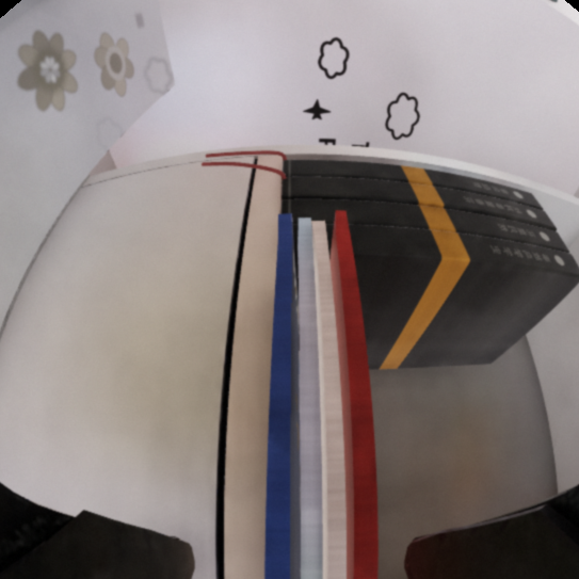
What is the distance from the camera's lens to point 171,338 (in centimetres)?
12.9

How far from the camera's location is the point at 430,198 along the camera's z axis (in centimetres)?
18.3

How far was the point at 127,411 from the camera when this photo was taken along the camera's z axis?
0.354ft

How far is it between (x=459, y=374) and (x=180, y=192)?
36.6cm

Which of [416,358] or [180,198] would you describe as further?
[416,358]

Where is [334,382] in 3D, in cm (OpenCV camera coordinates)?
(1.1, 2.3, 7.1)

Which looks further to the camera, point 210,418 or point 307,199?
point 307,199

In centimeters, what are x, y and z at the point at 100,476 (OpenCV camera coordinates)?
(-8.1, 7.5, 9.0)

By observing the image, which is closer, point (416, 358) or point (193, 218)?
point (193, 218)

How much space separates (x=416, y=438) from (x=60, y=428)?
1.086ft

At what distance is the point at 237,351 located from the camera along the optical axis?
12.4 cm

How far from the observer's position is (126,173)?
0.748 feet

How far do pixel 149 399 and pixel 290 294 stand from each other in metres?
0.078

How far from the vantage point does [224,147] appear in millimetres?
1338

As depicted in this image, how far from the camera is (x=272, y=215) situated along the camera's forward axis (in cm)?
17.6

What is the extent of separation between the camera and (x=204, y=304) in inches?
5.48

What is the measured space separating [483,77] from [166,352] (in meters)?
1.592
